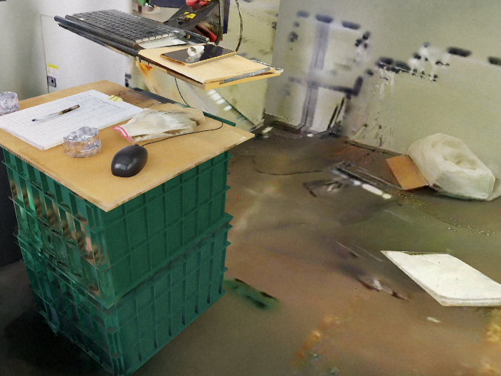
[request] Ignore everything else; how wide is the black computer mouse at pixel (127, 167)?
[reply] 5.8 cm.
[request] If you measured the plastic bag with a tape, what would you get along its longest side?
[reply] 36.4 cm.
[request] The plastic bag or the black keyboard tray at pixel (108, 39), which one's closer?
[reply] The black keyboard tray.
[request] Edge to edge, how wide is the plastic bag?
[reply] 22.7 cm.
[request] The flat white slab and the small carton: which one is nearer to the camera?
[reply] The flat white slab.
